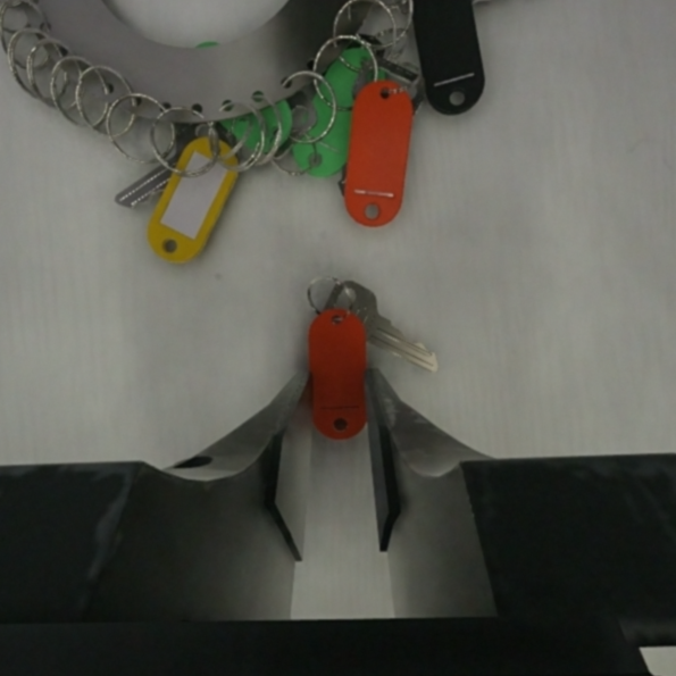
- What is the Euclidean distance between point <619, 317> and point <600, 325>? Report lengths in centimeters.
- 0.8 centimeters
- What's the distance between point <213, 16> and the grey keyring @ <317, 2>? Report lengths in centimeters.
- 4.3 centimeters
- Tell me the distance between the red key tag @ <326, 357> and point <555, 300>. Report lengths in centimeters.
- 9.0 centimeters
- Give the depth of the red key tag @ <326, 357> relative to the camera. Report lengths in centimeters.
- 14.9 centimeters
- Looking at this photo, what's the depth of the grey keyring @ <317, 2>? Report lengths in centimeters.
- 14.1 centimeters
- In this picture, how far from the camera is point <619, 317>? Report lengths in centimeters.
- 15.1 centimeters
